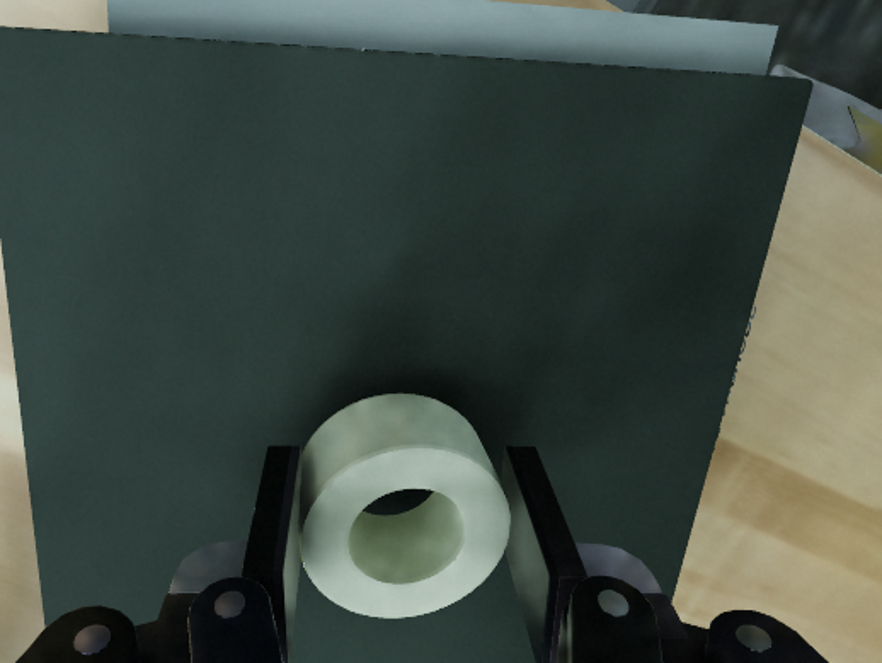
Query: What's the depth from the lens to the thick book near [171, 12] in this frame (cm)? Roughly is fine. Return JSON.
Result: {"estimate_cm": 14}
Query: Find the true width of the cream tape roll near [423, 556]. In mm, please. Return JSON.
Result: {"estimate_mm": 42}
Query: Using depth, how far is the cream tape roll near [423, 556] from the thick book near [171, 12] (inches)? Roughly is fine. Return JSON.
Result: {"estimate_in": 5}
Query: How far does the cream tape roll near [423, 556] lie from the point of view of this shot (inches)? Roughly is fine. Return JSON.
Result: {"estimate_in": 6}
